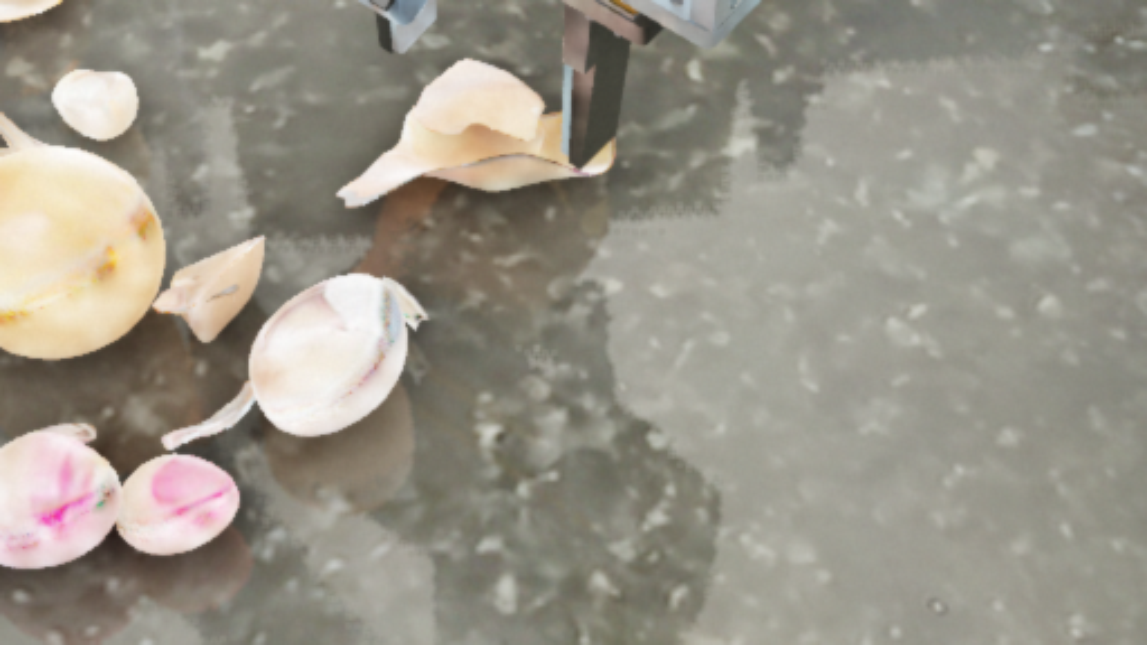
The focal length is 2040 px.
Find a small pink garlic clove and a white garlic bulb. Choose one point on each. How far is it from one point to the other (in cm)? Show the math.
Small pink garlic clove: pixel (189, 509), depth ≈ 47.6 cm
White garlic bulb: pixel (310, 379), depth ≈ 48.8 cm
Difference across the image ≈ 4.0 cm
Depth difference = 48.8 − 47.6 = 1.2 cm
Total distance = √(difference across the image² + depth difference²) = √(4.0² + 1.2²) = 4.2 cm
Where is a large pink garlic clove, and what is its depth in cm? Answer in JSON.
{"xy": [48, 478], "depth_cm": 46.8}
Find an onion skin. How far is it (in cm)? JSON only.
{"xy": [464, 139], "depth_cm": 57.1}
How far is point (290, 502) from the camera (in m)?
0.504
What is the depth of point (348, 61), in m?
0.589
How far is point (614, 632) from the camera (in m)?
0.486
